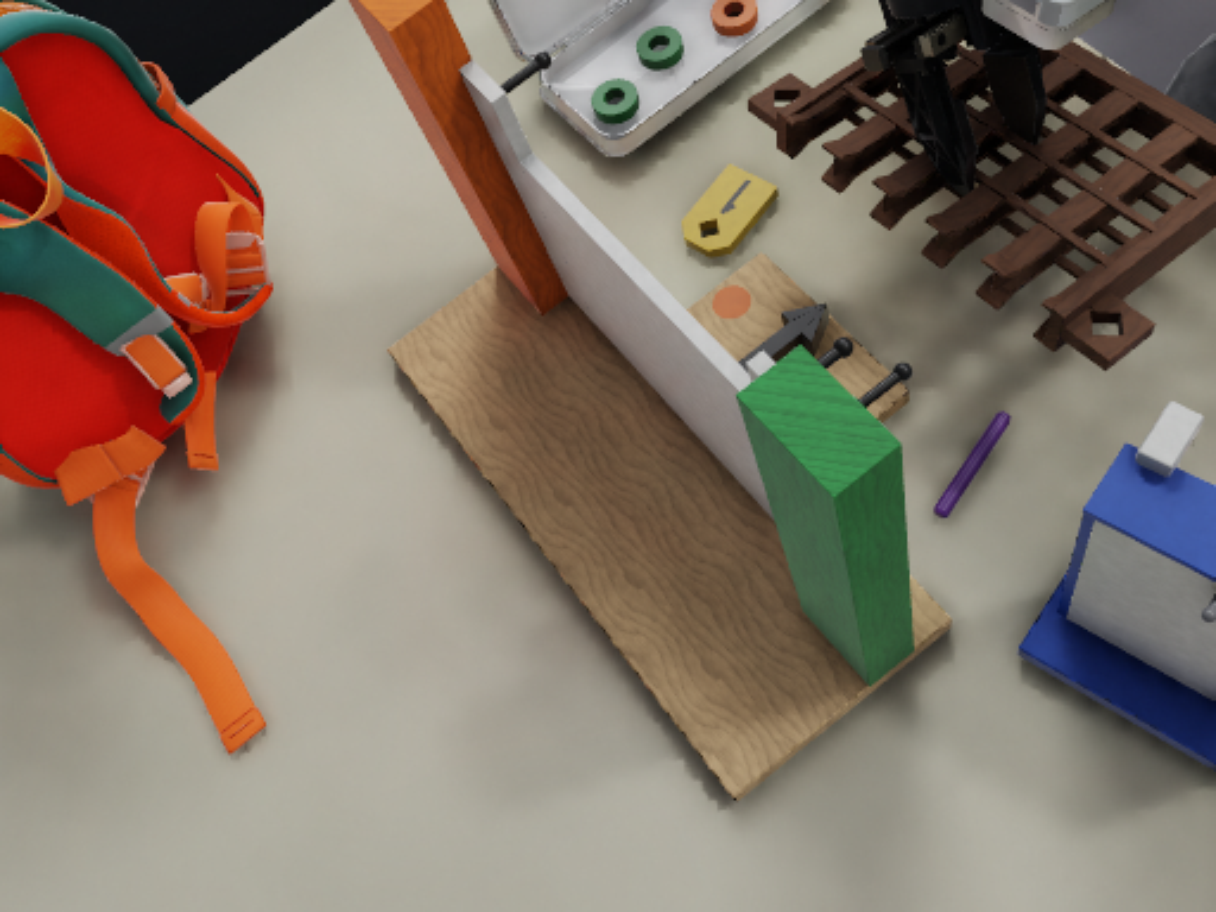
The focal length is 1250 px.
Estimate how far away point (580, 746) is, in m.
0.631
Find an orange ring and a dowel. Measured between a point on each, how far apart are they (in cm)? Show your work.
Orange ring: pixel (720, 15), depth ≈ 79.6 cm
Dowel: pixel (958, 478), depth ≈ 63.5 cm
Gap in the image plane ≈ 31.2 cm
Depth gap = 79.6 − 63.5 = 16.1 cm
Straight-line distance = √(gap in the image plane² + depth gap²) = √(31.2² + 16.1²) = 35.1 cm
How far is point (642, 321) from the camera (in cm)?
58.8
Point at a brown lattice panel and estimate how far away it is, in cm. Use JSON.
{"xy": [1162, 155], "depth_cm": 59.2}
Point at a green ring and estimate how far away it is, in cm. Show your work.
Location: (654, 58)
Opposite edges: (636, 48), (683, 48)
Size in the image = 683 − 636 = 47 px
Actual size ≈ 3.0 cm
Depth = focal length × actual size / size in the image = 1250 × 3.0 / 47 = 79.8 cm
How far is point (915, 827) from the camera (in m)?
0.577
